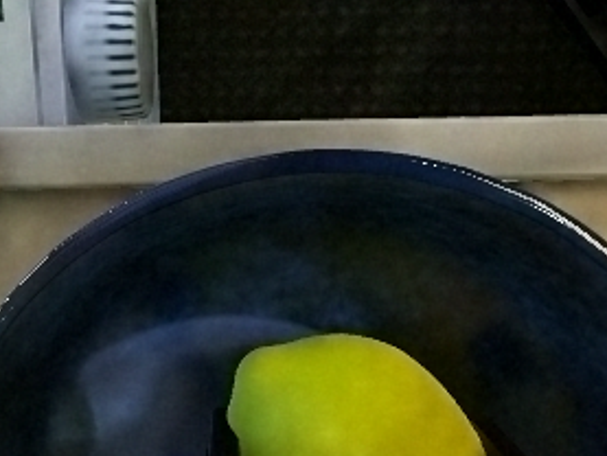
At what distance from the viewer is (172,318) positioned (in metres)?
0.167

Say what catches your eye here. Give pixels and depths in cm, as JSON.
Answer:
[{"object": "thermostat knob", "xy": [106, 12], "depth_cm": 27.2}]

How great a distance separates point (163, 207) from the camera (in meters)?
0.118

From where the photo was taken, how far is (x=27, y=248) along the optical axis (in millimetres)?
180

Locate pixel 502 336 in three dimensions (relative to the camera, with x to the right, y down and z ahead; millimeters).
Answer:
(55, 33, 174)

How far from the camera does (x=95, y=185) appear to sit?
17.6 centimetres

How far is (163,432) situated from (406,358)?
3.24 inches

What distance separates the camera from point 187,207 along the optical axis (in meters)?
0.125

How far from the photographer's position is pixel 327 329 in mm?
180

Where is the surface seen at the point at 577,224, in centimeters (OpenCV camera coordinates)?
(5.3, 0.1, 12.9)

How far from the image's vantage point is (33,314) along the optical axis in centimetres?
12.2

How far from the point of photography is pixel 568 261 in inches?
5.34
